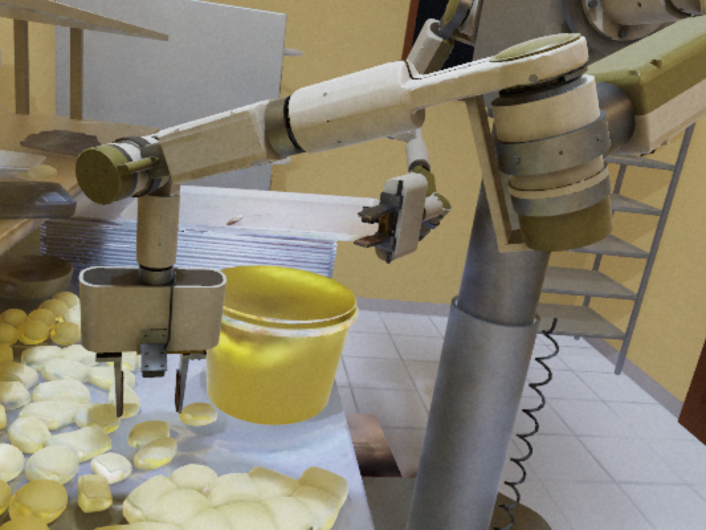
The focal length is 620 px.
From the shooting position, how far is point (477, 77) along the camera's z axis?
0.417 metres

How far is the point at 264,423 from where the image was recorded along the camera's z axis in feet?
2.659

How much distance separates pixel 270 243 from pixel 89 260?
14.53 inches

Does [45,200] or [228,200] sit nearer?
[45,200]

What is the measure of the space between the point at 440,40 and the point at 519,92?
0.970 metres

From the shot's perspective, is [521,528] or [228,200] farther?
[228,200]

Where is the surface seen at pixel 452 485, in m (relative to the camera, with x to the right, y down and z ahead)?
(0.181, 0.401, 1.123)

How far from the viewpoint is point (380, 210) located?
102.9cm

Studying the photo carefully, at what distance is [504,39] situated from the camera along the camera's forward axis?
958mm

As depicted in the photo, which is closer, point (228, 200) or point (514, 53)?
point (514, 53)

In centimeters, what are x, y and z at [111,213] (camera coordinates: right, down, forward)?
(-52.7, -11.1, 133.6)

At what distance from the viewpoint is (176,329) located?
0.679 metres

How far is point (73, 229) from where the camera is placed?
1.219 metres

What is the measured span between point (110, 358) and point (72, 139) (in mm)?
727

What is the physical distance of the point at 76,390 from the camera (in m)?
0.784

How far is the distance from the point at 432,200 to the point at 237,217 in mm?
431

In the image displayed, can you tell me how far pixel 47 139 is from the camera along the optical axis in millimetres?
1189

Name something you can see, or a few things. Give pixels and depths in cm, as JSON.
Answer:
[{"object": "yellow container", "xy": [330, 300], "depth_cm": 83.7}, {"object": "small dough chunk", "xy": [141, 431], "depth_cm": 72.6}]
